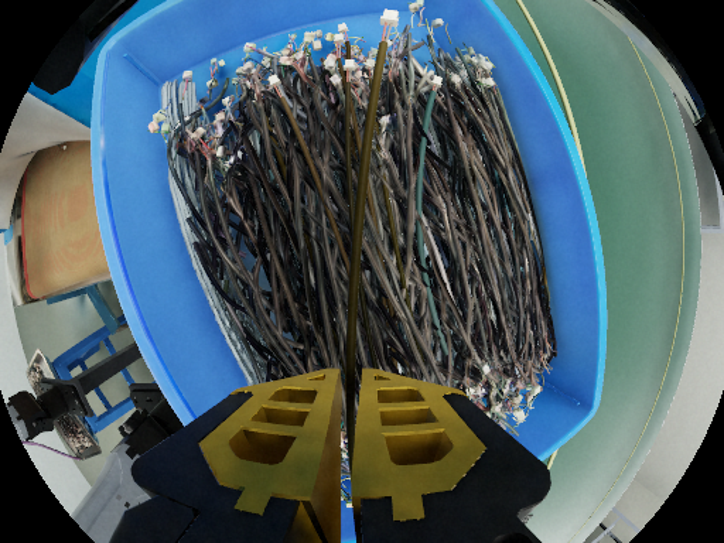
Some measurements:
Question: Is the distance from the camera to the blue stool seen at [94, 340] greater than the distance to the olive-brown cable seen at [352, 317]?
Answer: yep

Question: Could you check which is nearer to the camera, the spot at [617, 289] or the spot at [174, 258]?
Answer: spot at [174, 258]

Question: Need depth of the spot at [313, 20] from the camera. Measure in cm.
Answer: 15.1

Question: How far off is the spot at [577, 166] from whoever took this picture? Measure in cm.
Answer: 12.0

Question: Please compute the straight-line distance between the spot at [313, 20] and the olive-brown cable seen at [352, 317]. Measure in cm.
Answer: 24.7

Question: Less than 3.1 cm between the lens and the spot at [383, 385]?
Answer: nope

Question: Which lies at a shorter distance from the camera: the spot at [448, 270] or the spot at [639, 243]?
Answer: spot at [448, 270]

